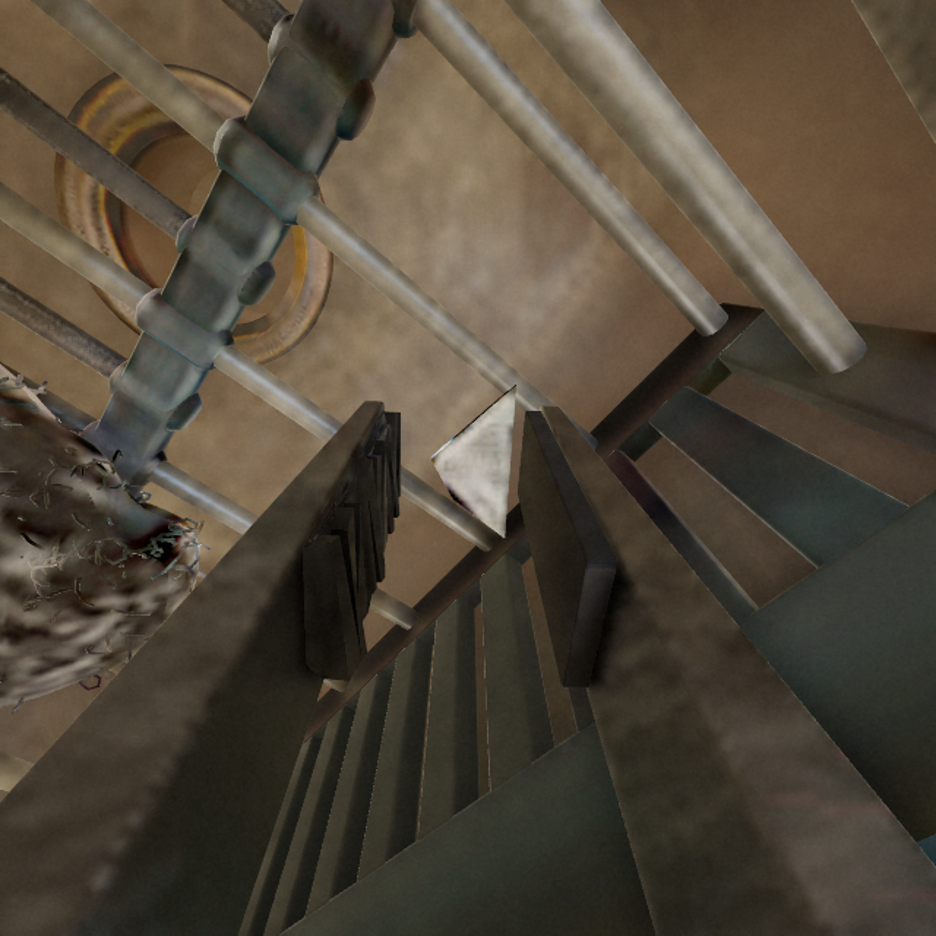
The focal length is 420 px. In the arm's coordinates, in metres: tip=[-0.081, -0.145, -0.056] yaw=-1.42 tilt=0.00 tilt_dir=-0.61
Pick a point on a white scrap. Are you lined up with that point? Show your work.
White scrap: at (477, 484)
Spot straight below the gripper: (460, 434)
Gap right in the image ≈ 0.005 m
Gap up in the image ≈ -0.013 m
Image right, in the arm's axes = (cos(yaw), sin(yaw)) = (cos(-1.42), sin(-1.42)) = (0.150, -0.989)
Image up, in the arm's axes = (-sin(yaw), cos(yaw)) = (0.989, 0.150)
Move = gap right × image right + gap up × image up = 0.005 × (0.150, -0.989) + (-0.013) × (0.989, 0.150) = (-0.012, -0.007) m
Target = tip + move = (-0.081, -0.145) + (-0.012, -0.007) = (-0.093, -0.152) m
Distance to move = √((-0.012)² + (-0.007)²) = 0.014 m
Lined up (within 0.02 m)? 0.014 < 0.02, so yes
